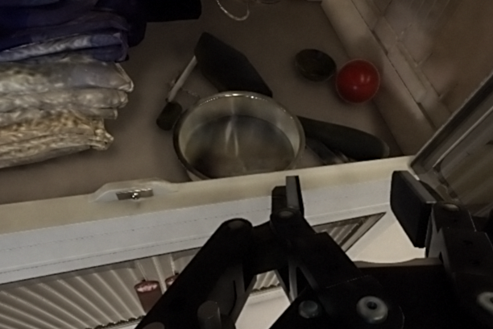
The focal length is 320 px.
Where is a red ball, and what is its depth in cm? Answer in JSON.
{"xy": [357, 76], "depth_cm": 28.2}
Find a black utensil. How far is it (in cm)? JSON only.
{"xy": [233, 72], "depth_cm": 27.2}
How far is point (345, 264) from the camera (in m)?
0.085
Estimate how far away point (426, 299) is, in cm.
8.2
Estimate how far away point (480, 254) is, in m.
0.087
